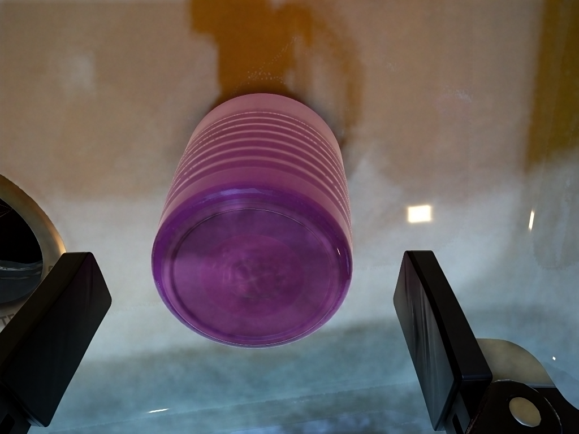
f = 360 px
Need depth of the purple cup at x=259, y=205 from the camera. [centimetres] Reply in plain English.
Answer: The picture puts the purple cup at x=259, y=205 at a depth of 9.0 cm.
I want to know how far the purple cup at x=259, y=205 is from the spot at pixel x=234, y=200. [centimetres] Reply in plain English.
Answer: The straight-line distance between the purple cup at x=259, y=205 and the spot at pixel x=234, y=200 is 0.6 cm.
Please report the distance between the lens and the spot at pixel x=247, y=152. [centimetres] Reply in plain English.
Answer: The depth of the spot at pixel x=247, y=152 is 10.4 cm.
Depth to the spot at pixel x=234, y=200, please. [centimetres] Reply in plain English.
Answer: Seen from the camera, the spot at pixel x=234, y=200 lies at a depth of 8.9 cm.
hey which is further back, the spot at pixel x=494, y=375 or the spot at pixel x=233, y=271
Reply in plain English.
Answer: Comparing the spot at pixel x=233, y=271 and the spot at pixel x=494, y=375, the more distant object is the spot at pixel x=233, y=271.
Find out if the spot at pixel x=238, y=260 is farther than 20 cm from the camera
Answer: no
Tell me the distance between the camera and the spot at pixel x=65, y=284. [centimetres] Reply in plain English.
Answer: Seen from the camera, the spot at pixel x=65, y=284 lies at a depth of 8.7 cm.
